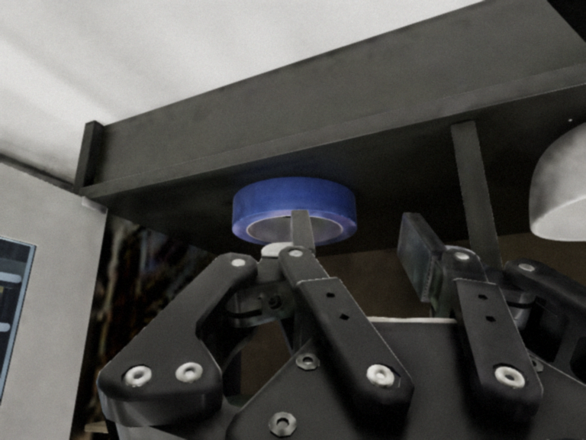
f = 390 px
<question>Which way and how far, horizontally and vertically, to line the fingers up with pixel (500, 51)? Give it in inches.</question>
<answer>3.7 inches right, then 2.8 inches up</answer>
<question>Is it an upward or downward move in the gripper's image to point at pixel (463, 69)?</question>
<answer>Up</answer>
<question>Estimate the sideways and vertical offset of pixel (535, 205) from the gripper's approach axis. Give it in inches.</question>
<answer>4.7 inches right, then 0.5 inches down</answer>
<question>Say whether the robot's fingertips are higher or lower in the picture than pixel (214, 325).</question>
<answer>Higher</answer>
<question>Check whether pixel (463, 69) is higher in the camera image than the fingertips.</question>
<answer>Yes</answer>
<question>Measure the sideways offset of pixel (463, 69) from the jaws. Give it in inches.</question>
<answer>3.0 inches right</answer>
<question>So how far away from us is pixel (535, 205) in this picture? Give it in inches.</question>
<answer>9.2 inches</answer>
